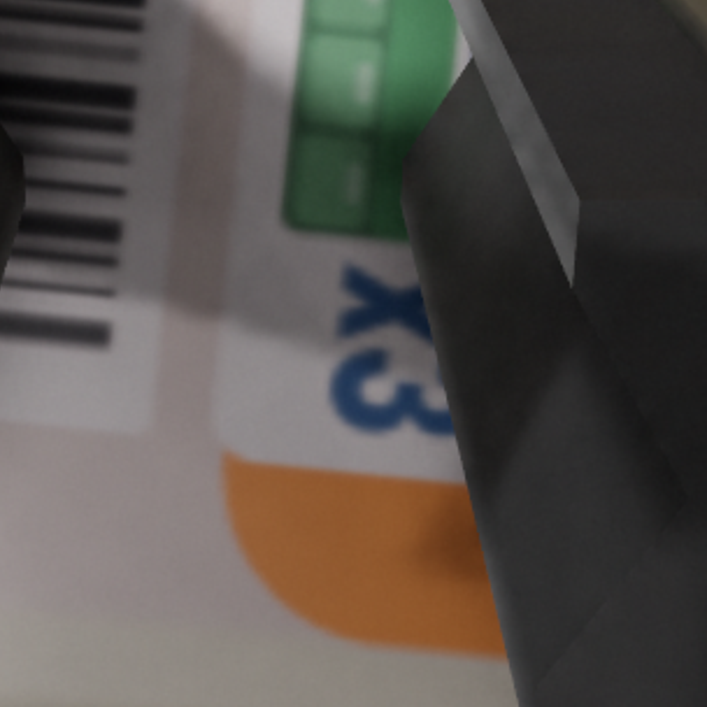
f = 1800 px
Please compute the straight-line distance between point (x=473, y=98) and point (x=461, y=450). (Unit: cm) 3 cm
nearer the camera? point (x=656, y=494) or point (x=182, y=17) Point (x=656, y=494)
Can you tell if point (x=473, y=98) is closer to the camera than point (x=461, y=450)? No
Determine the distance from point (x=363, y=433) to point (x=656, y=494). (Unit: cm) 5 cm
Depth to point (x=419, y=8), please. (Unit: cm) 12 cm
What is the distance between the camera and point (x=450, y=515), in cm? 12 cm
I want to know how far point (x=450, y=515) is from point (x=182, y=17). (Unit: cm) 4 cm
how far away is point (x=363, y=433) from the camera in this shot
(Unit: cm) 12 cm
